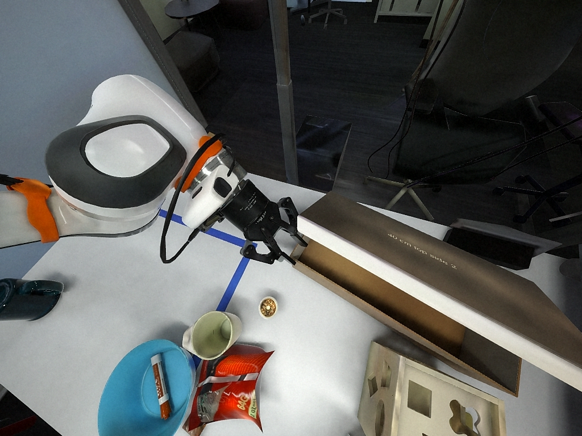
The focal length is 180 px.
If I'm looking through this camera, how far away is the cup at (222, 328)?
44.2 centimetres
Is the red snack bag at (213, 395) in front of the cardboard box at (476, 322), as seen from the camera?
no
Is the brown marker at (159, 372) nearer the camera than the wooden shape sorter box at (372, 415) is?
no
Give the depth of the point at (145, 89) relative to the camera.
21.1 centimetres
